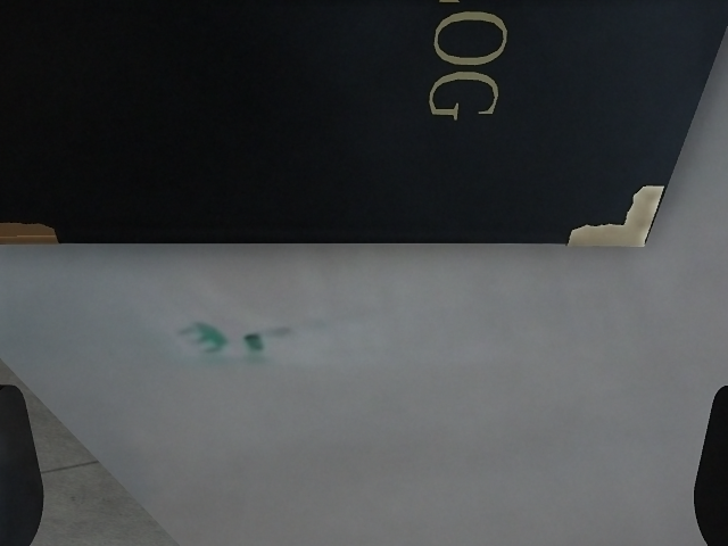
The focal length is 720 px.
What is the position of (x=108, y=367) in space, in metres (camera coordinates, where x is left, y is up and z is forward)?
(0.108, -0.040, 0.307)

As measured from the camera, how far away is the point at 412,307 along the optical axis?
11.18 inches

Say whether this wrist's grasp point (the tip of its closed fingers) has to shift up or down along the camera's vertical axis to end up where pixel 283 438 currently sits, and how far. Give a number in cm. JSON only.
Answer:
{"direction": "down", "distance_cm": 5.9}

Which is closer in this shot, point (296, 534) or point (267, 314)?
point (267, 314)

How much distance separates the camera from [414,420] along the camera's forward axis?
33.5 cm

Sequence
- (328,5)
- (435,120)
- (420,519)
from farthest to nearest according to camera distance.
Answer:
(420,519) > (435,120) > (328,5)

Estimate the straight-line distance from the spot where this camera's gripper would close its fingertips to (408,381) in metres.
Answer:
0.221

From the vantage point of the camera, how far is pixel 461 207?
0.224 metres

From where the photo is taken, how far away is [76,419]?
1.088 feet

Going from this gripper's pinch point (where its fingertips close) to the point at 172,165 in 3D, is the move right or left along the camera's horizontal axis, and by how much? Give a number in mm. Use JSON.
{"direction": "left", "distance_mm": 57}

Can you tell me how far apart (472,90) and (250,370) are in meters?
0.164

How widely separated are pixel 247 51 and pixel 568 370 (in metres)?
0.198

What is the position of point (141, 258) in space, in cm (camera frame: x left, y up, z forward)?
(8.1, 0.5, 26.5)

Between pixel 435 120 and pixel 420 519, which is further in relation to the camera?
pixel 420 519

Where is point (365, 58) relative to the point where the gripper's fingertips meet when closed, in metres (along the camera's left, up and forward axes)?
(0.000, 0.076, 0.092)

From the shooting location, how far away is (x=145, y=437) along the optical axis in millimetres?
342

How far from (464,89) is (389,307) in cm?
11.0

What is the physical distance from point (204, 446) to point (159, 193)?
168 mm

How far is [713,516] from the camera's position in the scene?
90 mm

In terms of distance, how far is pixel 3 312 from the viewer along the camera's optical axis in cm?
28.3

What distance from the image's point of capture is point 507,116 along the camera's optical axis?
7.94 inches

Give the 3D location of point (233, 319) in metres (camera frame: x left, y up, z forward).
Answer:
(0.052, -0.018, 0.287)

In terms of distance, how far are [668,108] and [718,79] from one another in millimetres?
31

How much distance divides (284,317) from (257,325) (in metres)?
0.012

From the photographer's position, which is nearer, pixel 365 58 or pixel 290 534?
pixel 365 58

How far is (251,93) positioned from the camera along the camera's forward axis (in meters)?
0.196

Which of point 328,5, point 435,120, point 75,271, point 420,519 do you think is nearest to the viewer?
point 328,5
